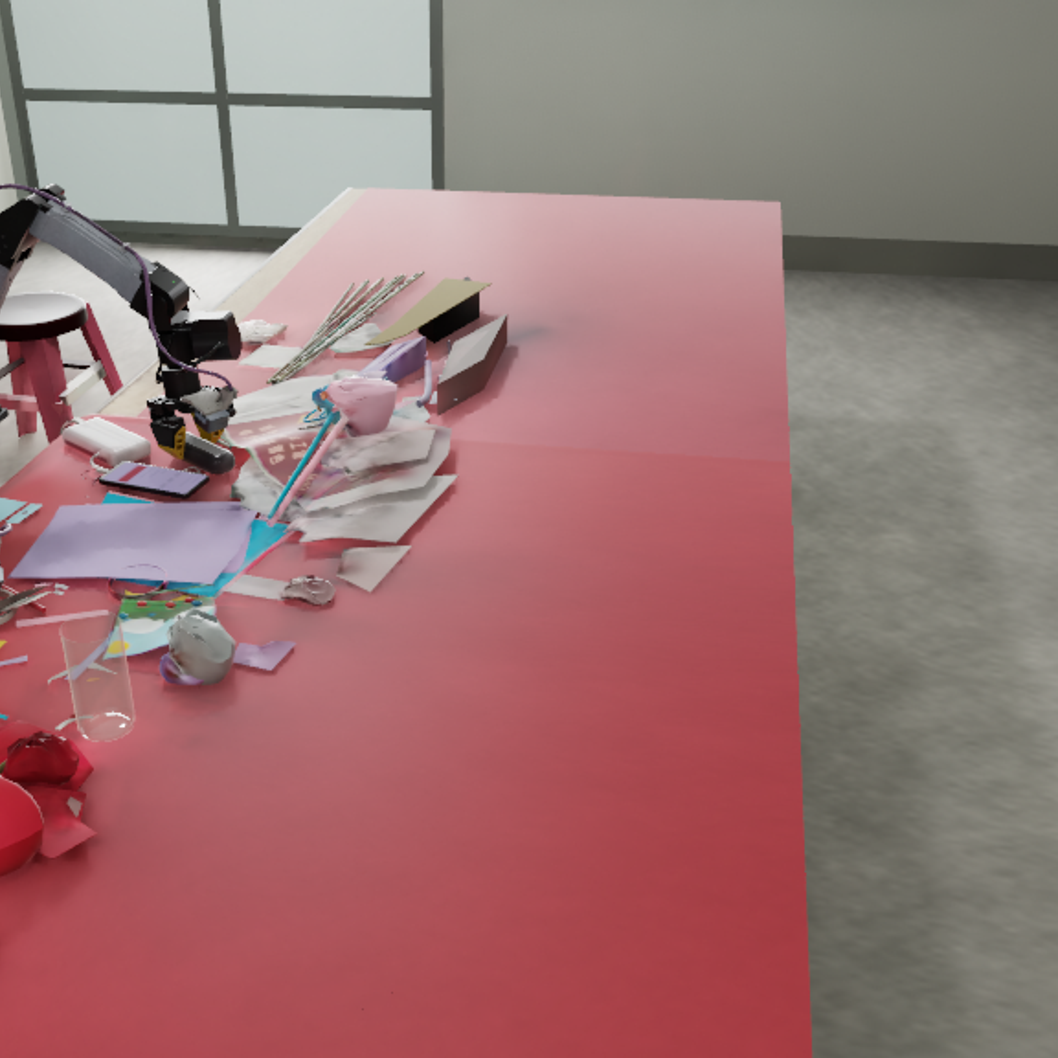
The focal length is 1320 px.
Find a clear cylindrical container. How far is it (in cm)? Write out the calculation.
Location: (103, 711)
Opposite edges: (94, 741), (99, 609)
Span in the image = sqrt((99 - 94)^2 + (741 - 609)^2) = 132 px
Real span: about 14.6 cm
Distance from the camera = focal length * real span / span in the image = 1320 * 14.6 / 132 = 146.0 cm
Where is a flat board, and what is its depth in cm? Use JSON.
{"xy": [458, 294], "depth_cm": 264.3}
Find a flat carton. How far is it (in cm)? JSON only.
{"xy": [472, 371], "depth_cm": 231.8}
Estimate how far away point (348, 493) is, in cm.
195.1
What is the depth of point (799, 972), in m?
1.166
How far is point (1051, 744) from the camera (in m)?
2.611
